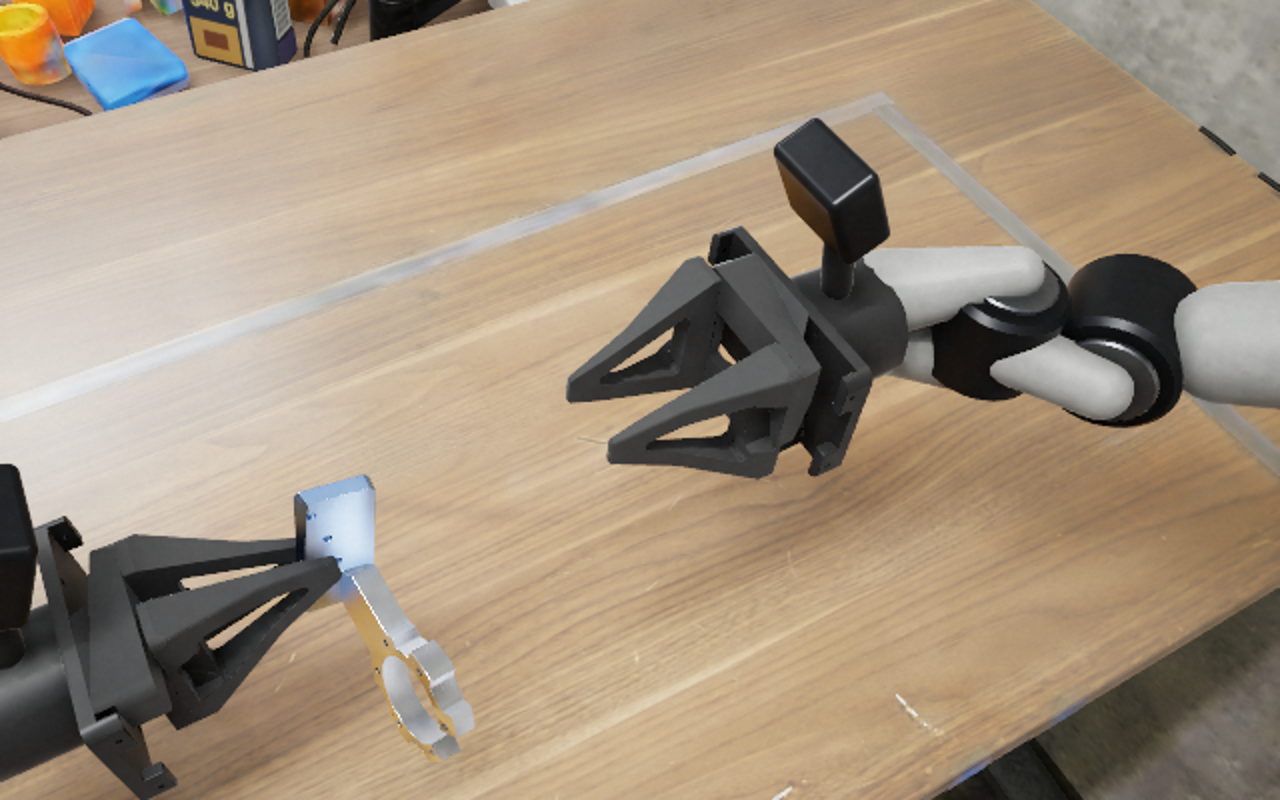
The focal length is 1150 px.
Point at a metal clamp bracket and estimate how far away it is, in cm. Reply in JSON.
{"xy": [331, 527], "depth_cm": 45.8}
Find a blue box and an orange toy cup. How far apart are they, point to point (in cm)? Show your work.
Blue box: pixel (127, 47), depth ~ 107.1 cm
Orange toy cup: pixel (35, 55), depth ~ 103.9 cm
Gap in the image plane ~ 7.1 cm
Depth gap = 107.1 - 103.9 = 3.2 cm
Straight-line distance = sqrt(gap in the image plane**2 + depth gap**2) = sqrt(7.1**2 + 3.2**2) = 7.8 cm
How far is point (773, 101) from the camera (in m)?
0.954
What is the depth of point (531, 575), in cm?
66.0
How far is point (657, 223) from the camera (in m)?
0.853
